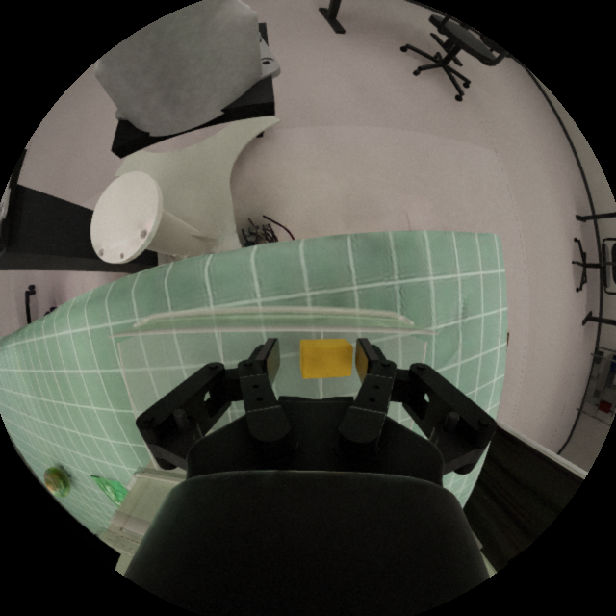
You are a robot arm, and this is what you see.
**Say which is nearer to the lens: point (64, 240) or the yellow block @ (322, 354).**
yellow block @ (322, 354)

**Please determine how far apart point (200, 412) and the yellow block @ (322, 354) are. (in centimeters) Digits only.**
8.8

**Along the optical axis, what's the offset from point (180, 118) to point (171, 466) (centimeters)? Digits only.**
-5.7

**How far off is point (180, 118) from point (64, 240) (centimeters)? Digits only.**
48.0

